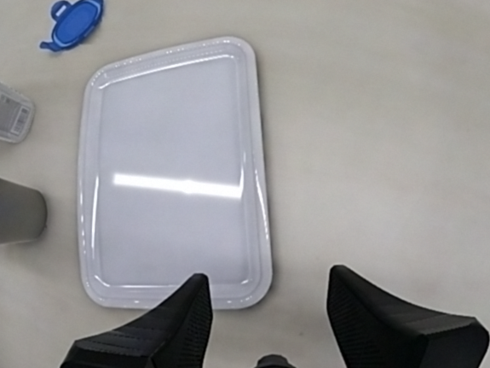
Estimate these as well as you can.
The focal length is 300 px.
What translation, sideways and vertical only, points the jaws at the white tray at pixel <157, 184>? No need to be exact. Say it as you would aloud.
left four inches / up zero inches

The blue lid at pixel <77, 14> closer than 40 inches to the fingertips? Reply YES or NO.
YES

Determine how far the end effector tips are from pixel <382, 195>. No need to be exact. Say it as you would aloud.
seven inches

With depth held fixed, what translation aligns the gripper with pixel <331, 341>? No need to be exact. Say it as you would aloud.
right two inches / down five inches

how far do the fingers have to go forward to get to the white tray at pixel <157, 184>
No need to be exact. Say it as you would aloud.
six inches

